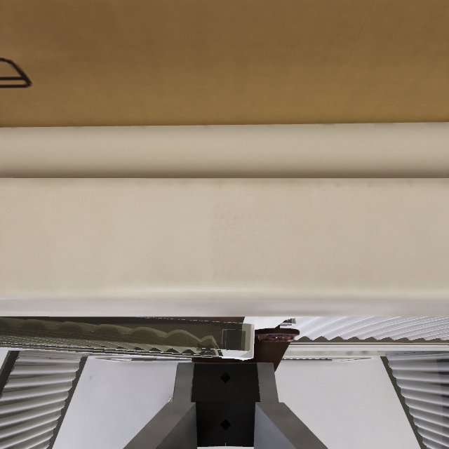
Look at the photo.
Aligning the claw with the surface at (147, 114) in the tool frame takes 19 millimeters to the left and 81 millimeters up.
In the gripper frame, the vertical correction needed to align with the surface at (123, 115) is 80 millimeters up.
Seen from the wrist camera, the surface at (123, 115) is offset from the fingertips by 26 millimeters to the left.
